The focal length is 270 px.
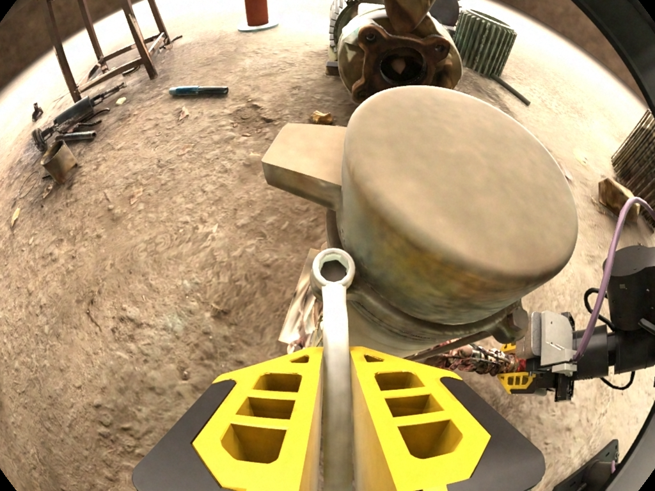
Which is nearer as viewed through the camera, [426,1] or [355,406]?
[355,406]

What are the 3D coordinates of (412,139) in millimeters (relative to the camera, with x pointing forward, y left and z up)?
(85, -29, 36)

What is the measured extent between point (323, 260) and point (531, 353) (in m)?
0.213

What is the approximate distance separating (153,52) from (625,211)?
4.069 feet

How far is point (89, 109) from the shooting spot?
59.2 centimetres

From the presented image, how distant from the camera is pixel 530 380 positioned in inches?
8.30

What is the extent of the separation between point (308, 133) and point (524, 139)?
0.326 feet

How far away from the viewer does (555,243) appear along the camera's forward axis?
68 mm

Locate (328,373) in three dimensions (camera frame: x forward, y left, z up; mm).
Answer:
(76, 0, -38)

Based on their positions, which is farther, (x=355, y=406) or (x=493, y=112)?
(x=493, y=112)

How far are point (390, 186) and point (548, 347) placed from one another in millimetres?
221

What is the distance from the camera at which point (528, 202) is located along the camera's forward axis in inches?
2.94

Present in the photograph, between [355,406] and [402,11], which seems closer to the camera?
[355,406]

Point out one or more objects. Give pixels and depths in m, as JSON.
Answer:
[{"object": "brown stool", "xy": [79, 88], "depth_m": 0.578}, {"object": "silver ring spanner", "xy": [332, 370], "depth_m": 0.076}, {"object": "green motor housing", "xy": [472, 41], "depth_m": 0.686}]

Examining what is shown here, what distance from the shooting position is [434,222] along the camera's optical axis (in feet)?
0.225

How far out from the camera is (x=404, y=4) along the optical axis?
303 millimetres

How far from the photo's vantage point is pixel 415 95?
102 mm

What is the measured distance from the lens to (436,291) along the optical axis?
0.256 ft
